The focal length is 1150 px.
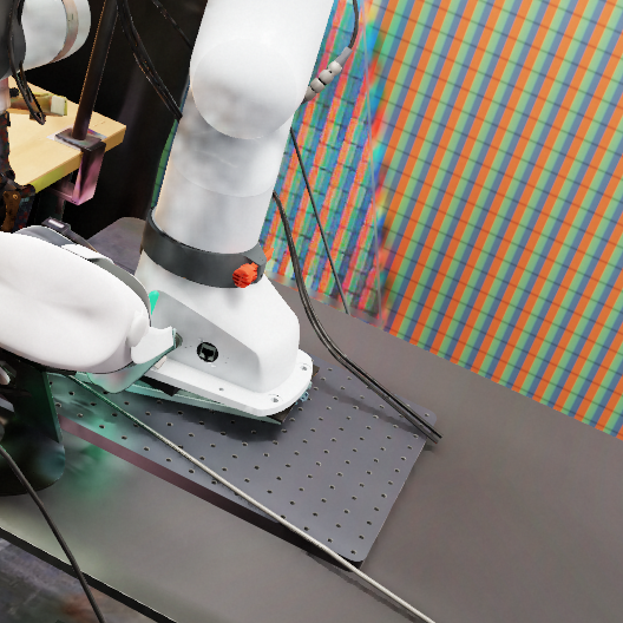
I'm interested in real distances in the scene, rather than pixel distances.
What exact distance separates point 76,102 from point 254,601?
103.5 cm

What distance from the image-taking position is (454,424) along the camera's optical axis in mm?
1379

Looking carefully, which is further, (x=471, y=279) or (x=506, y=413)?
(x=471, y=279)

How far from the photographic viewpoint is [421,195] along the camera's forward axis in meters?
1.91

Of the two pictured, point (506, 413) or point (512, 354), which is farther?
point (512, 354)

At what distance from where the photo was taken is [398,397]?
1.37 metres

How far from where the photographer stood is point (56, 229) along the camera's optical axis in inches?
54.57

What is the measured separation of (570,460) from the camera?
54.69 inches

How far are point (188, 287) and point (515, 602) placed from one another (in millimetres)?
450

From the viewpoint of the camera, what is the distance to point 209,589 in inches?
40.78

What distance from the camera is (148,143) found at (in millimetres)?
1813

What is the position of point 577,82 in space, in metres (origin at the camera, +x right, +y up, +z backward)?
(0.409, 0.353, -1.745)

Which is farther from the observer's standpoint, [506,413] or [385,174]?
[385,174]

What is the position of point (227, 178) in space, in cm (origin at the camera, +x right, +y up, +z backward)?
(-8.2, 13.0, -112.4)

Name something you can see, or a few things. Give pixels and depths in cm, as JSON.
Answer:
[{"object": "white vr headset", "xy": [82, 302], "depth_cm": 97.3}]

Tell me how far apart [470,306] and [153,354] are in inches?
38.60

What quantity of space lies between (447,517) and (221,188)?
42.1 centimetres

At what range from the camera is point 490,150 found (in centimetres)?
183.6
